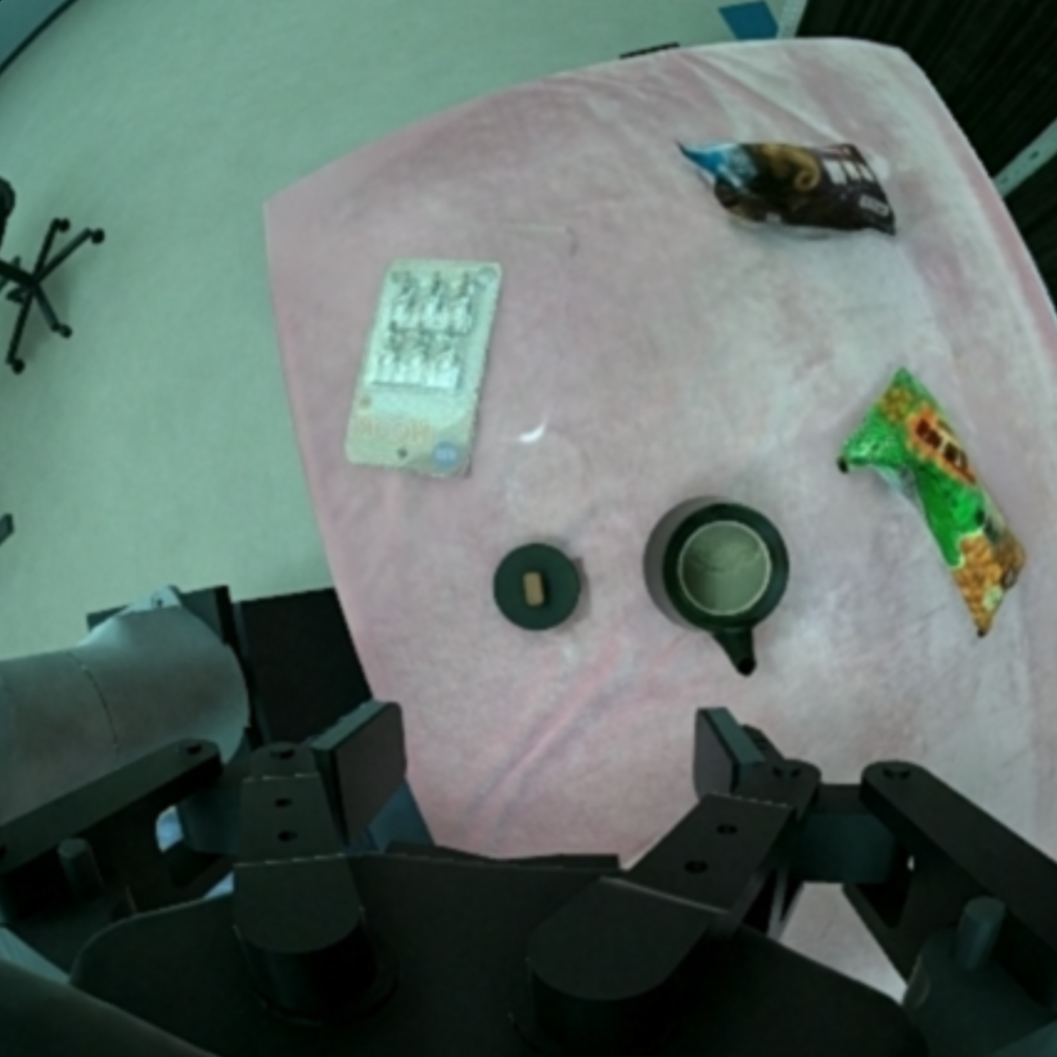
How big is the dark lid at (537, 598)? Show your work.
Real span ≈ 6.0 cm
Edge pixels: (537, 543), (537, 630)
Span in the image = 630 - 543 = 87 px
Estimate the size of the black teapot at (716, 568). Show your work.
Real span ≈ 9.5 cm
Edge pixels: (657, 523), (772, 610)
Span in the image = sqrt((772 - 657)^2 + (610 - 523)^2) = 144 px
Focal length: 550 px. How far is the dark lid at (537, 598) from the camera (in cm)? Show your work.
Depth = focal length * real span / span in the image = 550 * 6.0 / 87 = 37.9 cm
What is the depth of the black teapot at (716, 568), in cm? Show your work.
Depth = focal length * real span / span in the image = 550 * 9.5 / 144 = 36.3 cm
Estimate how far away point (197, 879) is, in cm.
6.3
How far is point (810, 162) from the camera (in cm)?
34.0
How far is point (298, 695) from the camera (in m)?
0.451
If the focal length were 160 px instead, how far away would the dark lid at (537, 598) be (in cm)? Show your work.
Depth = focal length * real span / span in the image = 160 * 6.0 / 87 = 11.0 cm
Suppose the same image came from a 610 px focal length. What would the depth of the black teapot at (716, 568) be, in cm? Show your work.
Depth = focal length * real span / span in the image = 610 * 9.5 / 144 = 40.2 cm
